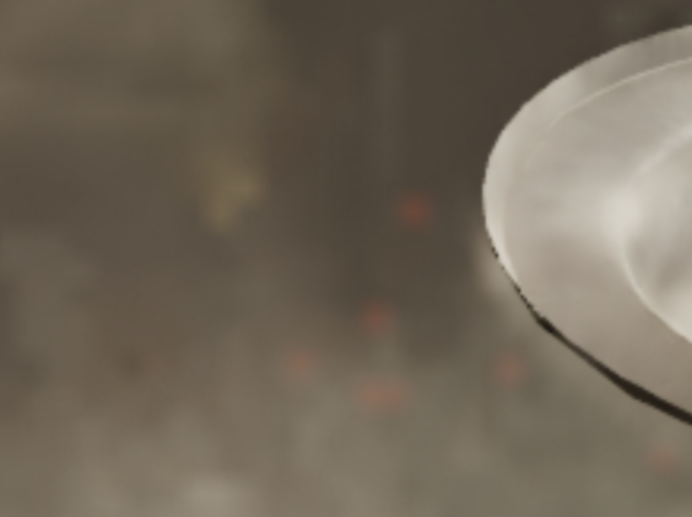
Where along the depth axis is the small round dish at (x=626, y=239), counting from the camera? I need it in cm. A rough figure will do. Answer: 13 centimeters.
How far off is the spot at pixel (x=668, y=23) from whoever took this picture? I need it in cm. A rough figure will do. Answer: 16 centimeters.
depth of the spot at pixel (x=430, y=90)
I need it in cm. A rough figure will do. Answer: 15 centimeters.
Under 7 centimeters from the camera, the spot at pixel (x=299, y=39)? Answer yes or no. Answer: No.
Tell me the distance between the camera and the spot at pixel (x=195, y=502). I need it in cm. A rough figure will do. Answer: 9 centimeters.
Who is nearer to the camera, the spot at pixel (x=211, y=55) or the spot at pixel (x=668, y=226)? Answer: The spot at pixel (x=668, y=226).
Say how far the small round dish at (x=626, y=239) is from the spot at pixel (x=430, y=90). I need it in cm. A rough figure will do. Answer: 4 centimeters.
